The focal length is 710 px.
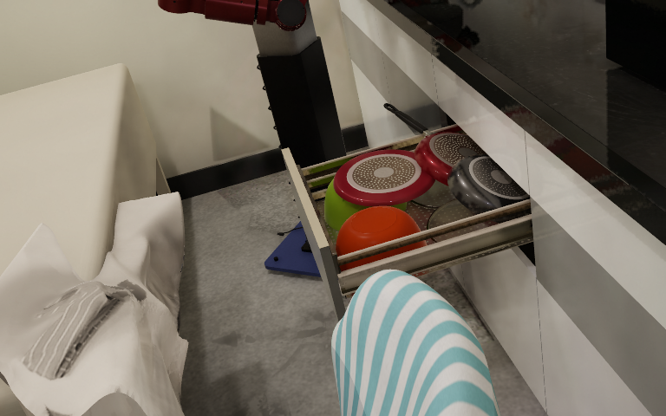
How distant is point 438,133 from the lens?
190.0cm

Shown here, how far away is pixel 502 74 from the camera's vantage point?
146.0 cm

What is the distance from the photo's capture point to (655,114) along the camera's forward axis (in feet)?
3.990

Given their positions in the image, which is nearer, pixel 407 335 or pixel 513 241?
pixel 407 335

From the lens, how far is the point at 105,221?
170.6 centimetres

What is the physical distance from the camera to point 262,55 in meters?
2.264

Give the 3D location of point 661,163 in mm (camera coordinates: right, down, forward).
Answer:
(500, -68, 1083)

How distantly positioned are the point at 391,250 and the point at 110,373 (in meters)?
0.654

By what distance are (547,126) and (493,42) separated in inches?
19.78

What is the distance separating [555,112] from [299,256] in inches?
58.51

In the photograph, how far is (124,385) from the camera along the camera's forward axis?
1196mm

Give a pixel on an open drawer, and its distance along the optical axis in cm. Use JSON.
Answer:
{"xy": [300, 185], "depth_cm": 172.0}

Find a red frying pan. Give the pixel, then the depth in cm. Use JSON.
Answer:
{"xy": [375, 179], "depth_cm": 179.5}

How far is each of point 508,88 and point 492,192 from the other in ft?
1.026

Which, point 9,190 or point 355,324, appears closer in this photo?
point 355,324

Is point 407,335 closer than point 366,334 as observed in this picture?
Yes

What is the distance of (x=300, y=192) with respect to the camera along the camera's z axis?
169.0 cm

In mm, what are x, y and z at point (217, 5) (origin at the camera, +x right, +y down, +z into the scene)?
(-300, -525, 1845)

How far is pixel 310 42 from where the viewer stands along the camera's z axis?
2261 millimetres
